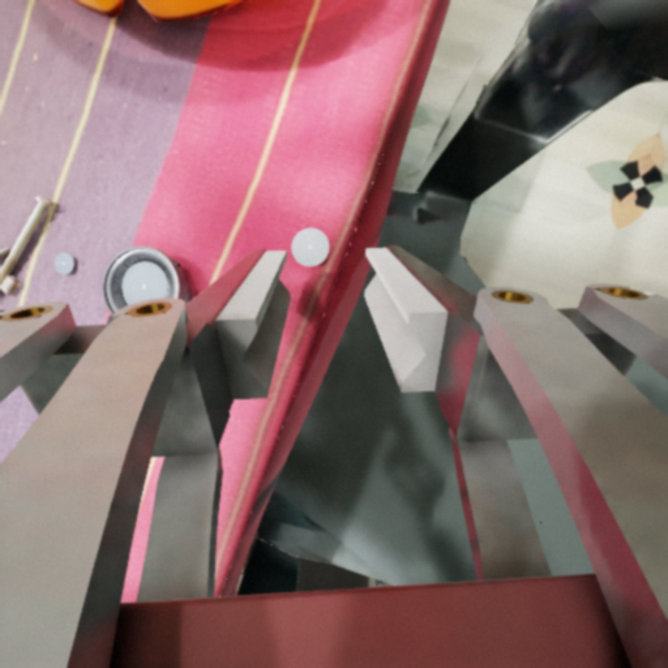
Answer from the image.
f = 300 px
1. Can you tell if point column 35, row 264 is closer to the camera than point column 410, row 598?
nope
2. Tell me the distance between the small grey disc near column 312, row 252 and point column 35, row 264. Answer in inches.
~5.4 inches
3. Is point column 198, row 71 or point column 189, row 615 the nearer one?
point column 189, row 615
